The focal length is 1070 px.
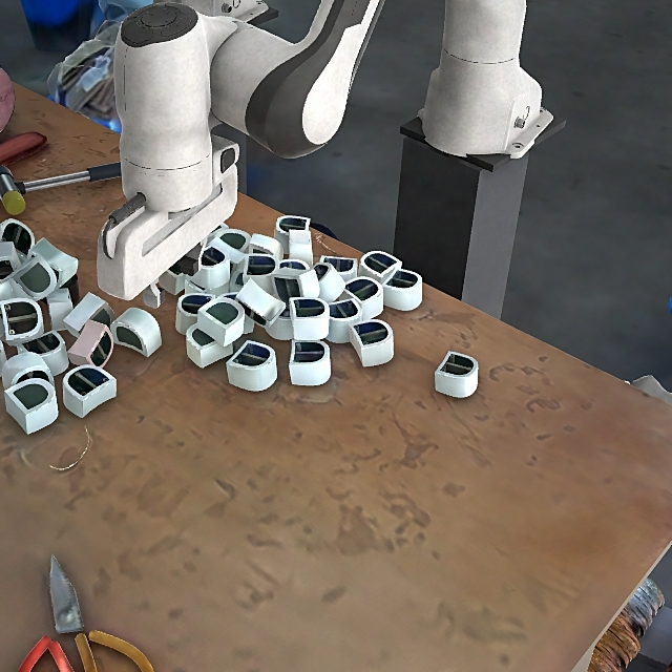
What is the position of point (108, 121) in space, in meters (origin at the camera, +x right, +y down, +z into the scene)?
(-0.557, -0.526, 2.630)

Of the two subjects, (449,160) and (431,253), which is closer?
(449,160)

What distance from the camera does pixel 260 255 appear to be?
1253mm

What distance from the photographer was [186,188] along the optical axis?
1.022m

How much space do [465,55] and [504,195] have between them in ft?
0.813

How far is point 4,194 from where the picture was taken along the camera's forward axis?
4.581 ft

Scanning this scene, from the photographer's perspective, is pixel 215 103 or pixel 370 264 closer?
pixel 215 103

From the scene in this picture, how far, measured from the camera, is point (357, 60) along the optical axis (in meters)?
1.012

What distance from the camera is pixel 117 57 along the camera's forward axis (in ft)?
3.148

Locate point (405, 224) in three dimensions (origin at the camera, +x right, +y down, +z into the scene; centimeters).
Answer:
(11.1, -17.7, 170.2)

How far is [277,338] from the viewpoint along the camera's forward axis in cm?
122.0

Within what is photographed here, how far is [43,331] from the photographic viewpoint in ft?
3.972

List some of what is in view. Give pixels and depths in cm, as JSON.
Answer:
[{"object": "scissors", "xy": [62, 607], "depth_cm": 91.0}]

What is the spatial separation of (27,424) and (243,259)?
0.344 meters

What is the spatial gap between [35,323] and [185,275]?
0.629 ft

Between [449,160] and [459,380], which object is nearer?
[459,380]

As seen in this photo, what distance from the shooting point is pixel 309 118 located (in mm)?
973

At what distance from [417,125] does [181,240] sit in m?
0.655
